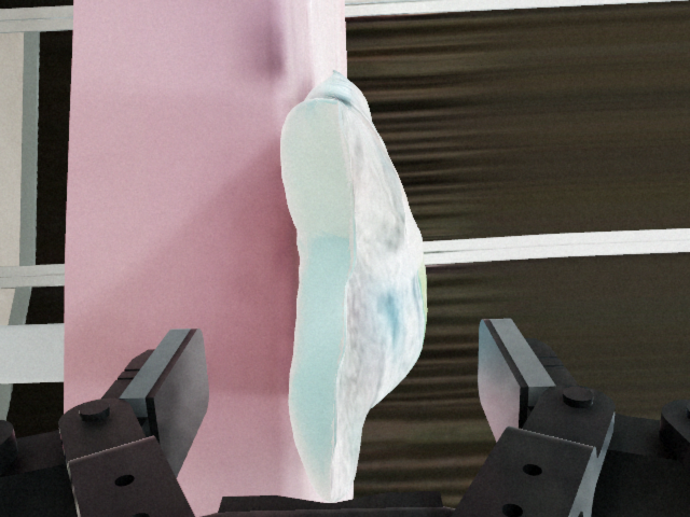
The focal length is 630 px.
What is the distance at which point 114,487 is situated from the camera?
3.21 inches

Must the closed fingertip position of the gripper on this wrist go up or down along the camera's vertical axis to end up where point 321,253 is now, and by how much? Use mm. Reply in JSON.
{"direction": "up", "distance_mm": 26}

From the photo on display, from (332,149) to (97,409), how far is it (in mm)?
81

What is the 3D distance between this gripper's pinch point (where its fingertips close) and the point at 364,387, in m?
0.012

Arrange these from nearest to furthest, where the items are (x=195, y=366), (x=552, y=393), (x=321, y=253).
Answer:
(x=552, y=393)
(x=195, y=366)
(x=321, y=253)

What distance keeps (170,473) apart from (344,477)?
0.213 feet

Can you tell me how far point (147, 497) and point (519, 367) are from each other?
7.4cm

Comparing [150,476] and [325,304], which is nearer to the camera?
[150,476]

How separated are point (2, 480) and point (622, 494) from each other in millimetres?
101

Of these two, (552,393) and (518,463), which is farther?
(552,393)

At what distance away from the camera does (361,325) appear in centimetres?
16.2

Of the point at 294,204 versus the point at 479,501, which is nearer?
the point at 479,501

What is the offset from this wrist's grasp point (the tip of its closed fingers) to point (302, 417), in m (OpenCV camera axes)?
(-0.009, 0.012, -0.008)

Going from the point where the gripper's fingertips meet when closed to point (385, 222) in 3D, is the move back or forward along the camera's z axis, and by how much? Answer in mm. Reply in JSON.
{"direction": "forward", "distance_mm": 28}

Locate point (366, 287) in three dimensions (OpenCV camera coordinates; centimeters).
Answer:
(0.6, 0.8, 16.8)

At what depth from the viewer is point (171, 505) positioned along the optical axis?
0.078 m

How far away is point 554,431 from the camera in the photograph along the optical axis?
99 millimetres

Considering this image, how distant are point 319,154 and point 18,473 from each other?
0.095 m

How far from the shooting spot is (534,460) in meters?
0.084

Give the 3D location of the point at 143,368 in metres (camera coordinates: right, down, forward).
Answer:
(-0.041, 0.023, 0.129)

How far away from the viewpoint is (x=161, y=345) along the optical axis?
0.140m

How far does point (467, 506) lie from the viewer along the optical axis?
0.247ft

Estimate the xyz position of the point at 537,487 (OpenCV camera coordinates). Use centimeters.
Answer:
(2.4, 2.9, 7.8)

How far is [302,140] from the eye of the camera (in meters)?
0.159

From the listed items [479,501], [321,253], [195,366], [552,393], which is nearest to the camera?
[479,501]

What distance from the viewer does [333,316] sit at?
156 millimetres
